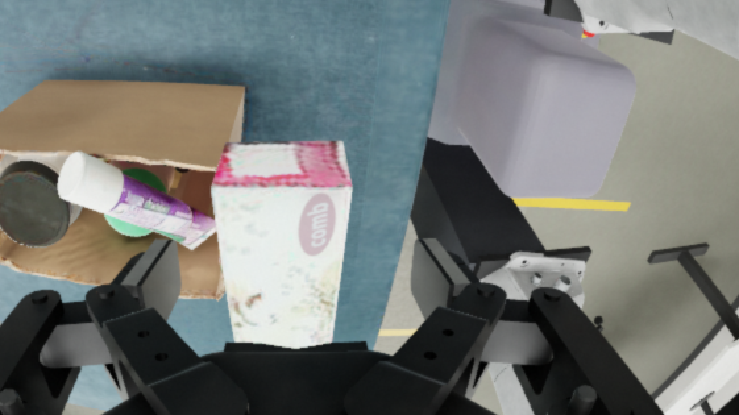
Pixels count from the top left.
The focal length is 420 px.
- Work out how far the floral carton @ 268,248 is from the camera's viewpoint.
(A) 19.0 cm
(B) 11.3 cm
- A
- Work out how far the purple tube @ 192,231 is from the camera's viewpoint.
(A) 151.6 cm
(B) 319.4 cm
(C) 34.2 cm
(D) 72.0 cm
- C
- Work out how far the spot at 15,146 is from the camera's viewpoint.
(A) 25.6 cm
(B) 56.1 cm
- A
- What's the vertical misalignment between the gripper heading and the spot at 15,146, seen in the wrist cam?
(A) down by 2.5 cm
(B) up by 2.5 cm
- B
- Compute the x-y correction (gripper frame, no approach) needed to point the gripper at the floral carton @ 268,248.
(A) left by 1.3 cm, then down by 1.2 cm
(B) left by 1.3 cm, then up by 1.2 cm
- A
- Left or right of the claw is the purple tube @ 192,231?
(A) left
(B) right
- A
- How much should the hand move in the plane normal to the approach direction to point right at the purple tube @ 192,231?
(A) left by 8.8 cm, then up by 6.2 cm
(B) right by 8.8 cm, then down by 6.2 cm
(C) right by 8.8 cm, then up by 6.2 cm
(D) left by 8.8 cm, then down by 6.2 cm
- D
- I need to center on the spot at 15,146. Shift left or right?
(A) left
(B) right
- A
